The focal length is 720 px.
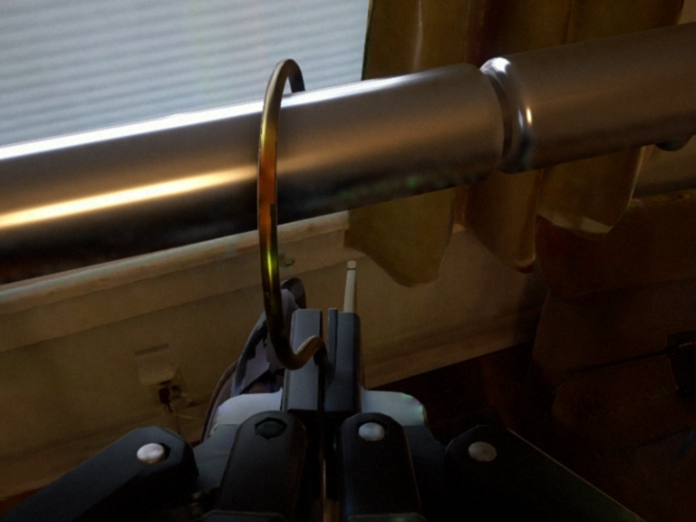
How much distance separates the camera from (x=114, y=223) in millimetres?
114

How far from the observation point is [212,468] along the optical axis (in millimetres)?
121

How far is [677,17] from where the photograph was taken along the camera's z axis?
979 mm

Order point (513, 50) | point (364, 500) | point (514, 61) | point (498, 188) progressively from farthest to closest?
point (498, 188)
point (513, 50)
point (514, 61)
point (364, 500)

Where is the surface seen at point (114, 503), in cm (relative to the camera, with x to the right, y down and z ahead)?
(-3.5, 3.6, 10.8)

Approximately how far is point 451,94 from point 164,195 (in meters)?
0.052

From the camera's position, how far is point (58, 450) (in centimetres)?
175.2

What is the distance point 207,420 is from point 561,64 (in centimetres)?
23.0

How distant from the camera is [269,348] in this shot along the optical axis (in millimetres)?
274

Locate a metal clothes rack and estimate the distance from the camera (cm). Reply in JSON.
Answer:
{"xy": [482, 137], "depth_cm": 12.6}

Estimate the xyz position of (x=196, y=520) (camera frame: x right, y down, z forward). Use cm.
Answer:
(-2.5, 4.2, 11.8)

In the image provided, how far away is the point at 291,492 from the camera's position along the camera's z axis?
109 millimetres

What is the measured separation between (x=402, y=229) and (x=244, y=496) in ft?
3.881

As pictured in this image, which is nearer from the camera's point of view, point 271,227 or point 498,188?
point 271,227

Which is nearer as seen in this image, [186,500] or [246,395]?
[186,500]

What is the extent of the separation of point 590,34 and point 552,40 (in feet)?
0.459

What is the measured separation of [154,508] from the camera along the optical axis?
11.4 centimetres

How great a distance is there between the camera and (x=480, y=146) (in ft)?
0.417
